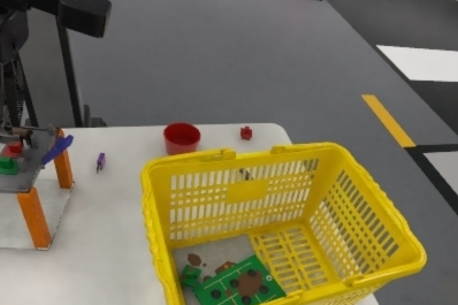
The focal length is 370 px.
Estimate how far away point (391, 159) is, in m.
2.119
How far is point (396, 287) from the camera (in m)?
1.494
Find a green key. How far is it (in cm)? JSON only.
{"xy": [8, 166], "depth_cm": 52.5}
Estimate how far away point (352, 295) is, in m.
0.535
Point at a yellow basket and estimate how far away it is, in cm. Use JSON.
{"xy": [154, 211], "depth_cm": 46.9}
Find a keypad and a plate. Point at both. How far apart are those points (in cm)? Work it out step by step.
Keypad: at (42, 154), depth: about 56.3 cm
Plate: at (215, 253), depth: about 64.4 cm
Offset in the image plane: about 30.8 cm
Depth offset = 64.4 - 56.3 = 8.1 cm
Distance = sqrt(offset in the image plane^2 + depth offset^2) = sqrt(30.8^2 + 8.1^2) = 31.8 cm
